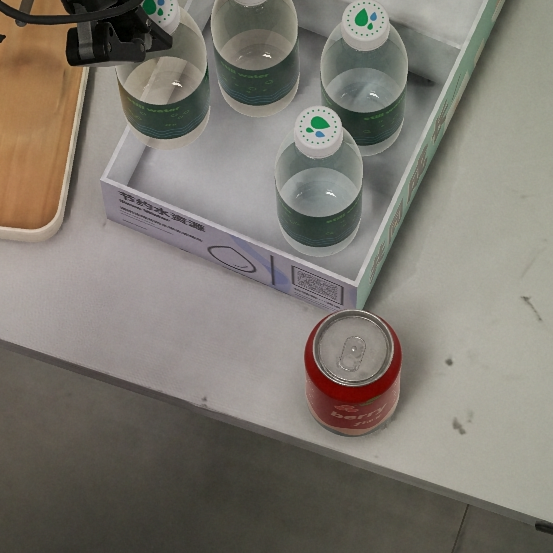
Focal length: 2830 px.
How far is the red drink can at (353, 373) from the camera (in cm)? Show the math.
True size ≈ 6.4 cm
Opposite edges: (305, 373), (400, 373)
Size in pixels = 400 − 305 = 95 px
Depth = focal length × true size ÷ size in pixels = 2830 × 6.4 ÷ 95 = 190.7 cm
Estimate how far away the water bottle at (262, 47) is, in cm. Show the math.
True size ≈ 6.0 cm
Opposite edges: (214, 53), (298, 44)
Size in pixels = √((298 − 214)² + (53 − 44)²) = 84 px
Depth = focal length × true size ÷ size in pixels = 2830 × 6.0 ÷ 84 = 202.1 cm
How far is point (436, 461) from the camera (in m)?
1.984
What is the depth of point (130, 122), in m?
1.912
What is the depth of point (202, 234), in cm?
199.1
